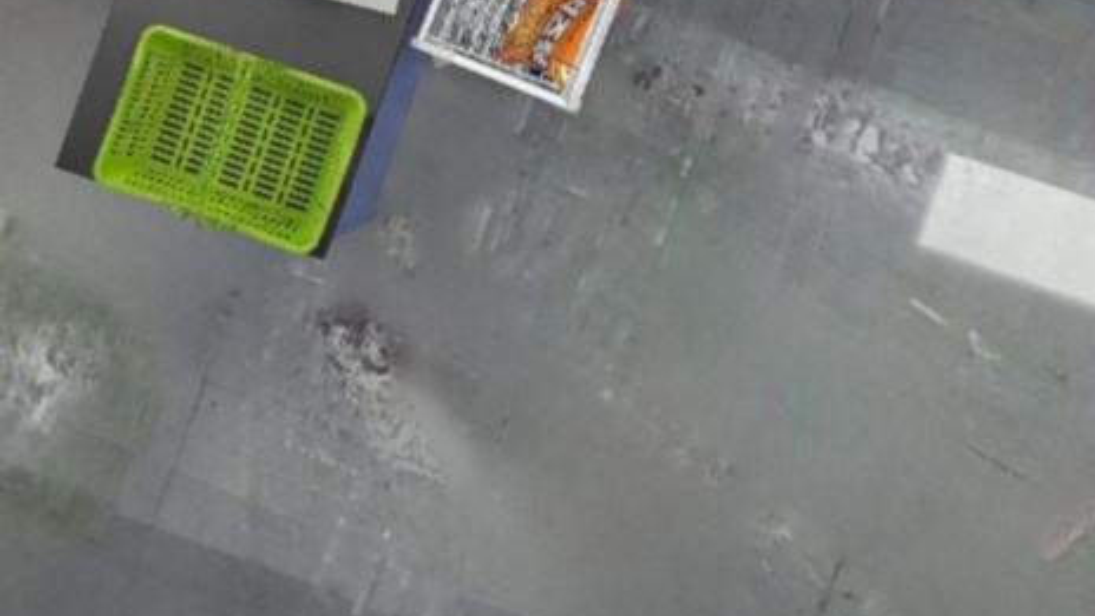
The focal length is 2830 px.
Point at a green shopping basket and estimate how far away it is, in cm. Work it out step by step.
Location: (171, 46)
Endpoints: (118, 102), (341, 183)
Apparent size = sqrt((341 - 118)^2 + (183 - 102)^2) = 237 px
Actual size ≈ 34.8 cm
Depth = focal length * actual size / apparent size = 2830 * 34.8 / 237 = 415.5 cm
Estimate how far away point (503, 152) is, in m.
5.26
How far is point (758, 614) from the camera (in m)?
5.28
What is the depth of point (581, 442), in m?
5.26
